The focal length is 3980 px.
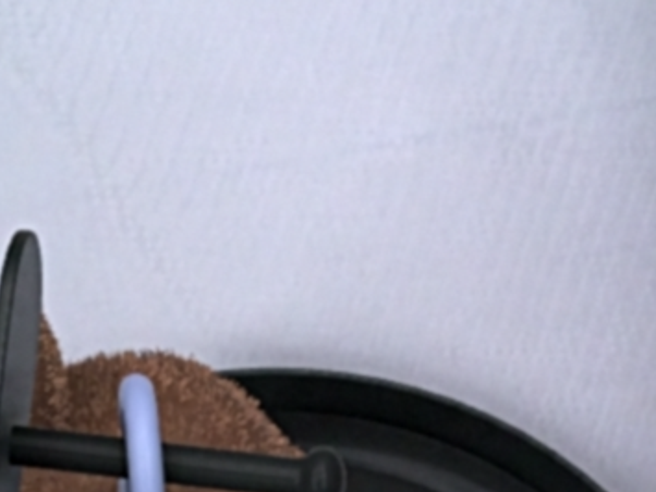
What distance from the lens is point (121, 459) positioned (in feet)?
1.582

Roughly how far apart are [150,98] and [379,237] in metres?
0.046

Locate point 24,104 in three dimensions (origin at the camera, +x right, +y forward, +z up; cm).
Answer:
(-5.2, 68.7, 2.4)

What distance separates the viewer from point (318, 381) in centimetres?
65.0

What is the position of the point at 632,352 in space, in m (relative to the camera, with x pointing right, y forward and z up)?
(0.052, 0.682, -0.018)

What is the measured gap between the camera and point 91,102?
0.688 metres

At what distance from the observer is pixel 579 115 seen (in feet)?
2.271

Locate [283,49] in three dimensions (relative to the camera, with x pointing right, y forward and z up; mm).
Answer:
(-8, 692, 34)

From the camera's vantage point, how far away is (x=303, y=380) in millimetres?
649

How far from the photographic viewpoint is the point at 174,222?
0.683m

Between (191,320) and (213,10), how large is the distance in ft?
0.183

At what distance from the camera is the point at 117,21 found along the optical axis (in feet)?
2.270

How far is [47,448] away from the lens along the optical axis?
483 mm

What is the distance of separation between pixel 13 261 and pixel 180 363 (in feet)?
0.288

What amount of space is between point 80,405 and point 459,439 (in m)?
0.130

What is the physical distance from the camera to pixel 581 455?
0.677m
